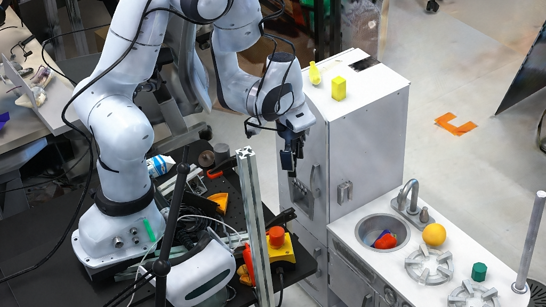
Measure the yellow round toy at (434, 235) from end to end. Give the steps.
Physical size ≈ 6.8 cm
Edge pixels: (421, 235), (446, 235)
Size in the image = 446 - 421 = 25 px
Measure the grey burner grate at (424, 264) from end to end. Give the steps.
Physical size ≈ 13.4 cm
Edge pixels: (404, 264), (453, 264)
Size in the image = 453 - 404 = 49 px
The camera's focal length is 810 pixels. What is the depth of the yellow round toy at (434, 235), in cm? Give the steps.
Distance = focal length * physical size / size in the image = 810 * 6.8 / 25 = 220.3 cm
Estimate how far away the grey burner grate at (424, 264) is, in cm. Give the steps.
Distance = focal length * physical size / size in the image = 810 * 13.4 / 49 = 221.5 cm
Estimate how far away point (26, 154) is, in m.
2.22
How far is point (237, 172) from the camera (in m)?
2.21
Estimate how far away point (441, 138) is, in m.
3.41
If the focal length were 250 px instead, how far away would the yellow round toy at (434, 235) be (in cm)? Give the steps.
Distance = focal length * physical size / size in the image = 250 * 6.8 / 25 = 68.0 cm
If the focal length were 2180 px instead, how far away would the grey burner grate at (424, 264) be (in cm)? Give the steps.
Distance = focal length * physical size / size in the image = 2180 * 13.4 / 49 = 596.2 cm
